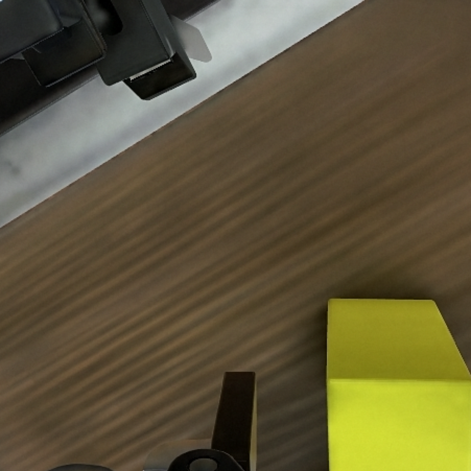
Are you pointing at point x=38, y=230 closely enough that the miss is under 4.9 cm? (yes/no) No.
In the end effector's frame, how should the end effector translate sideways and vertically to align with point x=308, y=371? 1.6 cm left, then 1.3 cm down.
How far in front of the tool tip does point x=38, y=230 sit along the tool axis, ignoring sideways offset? About 4.6 cm.
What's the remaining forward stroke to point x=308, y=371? About 4.5 cm.
